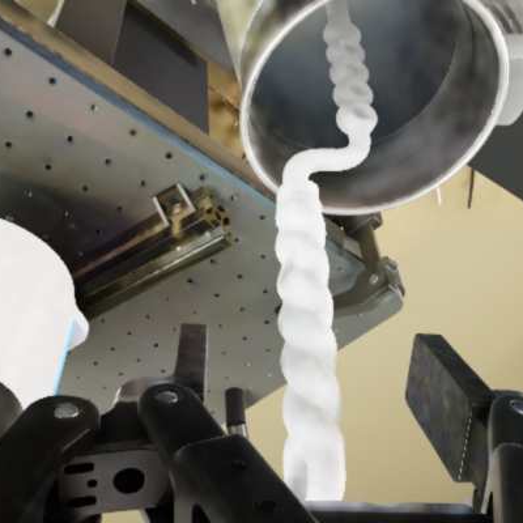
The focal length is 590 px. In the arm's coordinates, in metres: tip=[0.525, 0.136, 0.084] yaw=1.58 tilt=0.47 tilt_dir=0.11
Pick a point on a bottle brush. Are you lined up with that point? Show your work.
Bottle brush: pixel (300, 195)
Going straight down, the gripper lands at: (285, 239)
Gap right in the image: about 0.002 m
Gap up in the image: about 0.019 m
Image right, in the arm's axes = (cos(yaw), sin(yaw)) = (cos(1.58), sin(1.58)) = (-0.009, 1.000)
Image up, in the arm's axes = (-sin(yaw), cos(yaw)) = (-1.000, -0.009)
Move = gap right * image right + gap up * image up = 0.002 * (-0.009, 1.000) + 0.019 * (-1.000, -0.009) = (-0.019, 0.002) m
Goal = tip + move = (0.525, 0.136) + (-0.019, 0.002) = (0.506, 0.138) m
Distance to move = sqrt((-0.019)^2 + 0.002^2) = 0.019 m
Lined up (within 0.02 m)? 0.019 < 0.02, so yes
